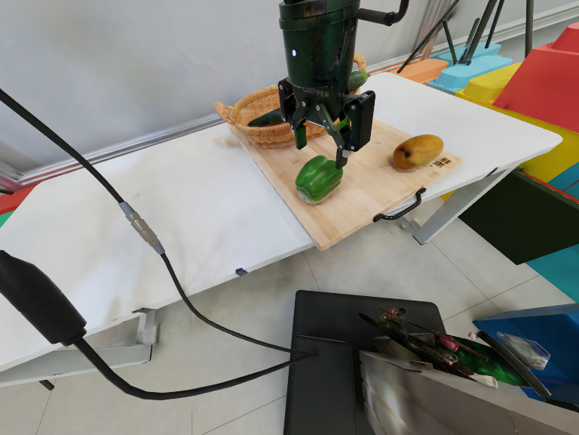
Operator: quick check: the green bell pepper located at (312, 176) or the point at (182, 411) closer to cam?
Robot: green bell pepper located at (312, 176)
Operator: The point at (134, 296) or the point at (56, 103): which one is nearer the camera?
Robot: point at (134, 296)
Operator: need distance the point at (56, 103) to the yellow brown potato located at (413, 151)
(Unit: cm) Just the number.
Robot: 113.2
Operator: Could you figure out which of the point at (280, 351) and the yellow brown potato located at (413, 151) is farther away?
Robot: point at (280, 351)
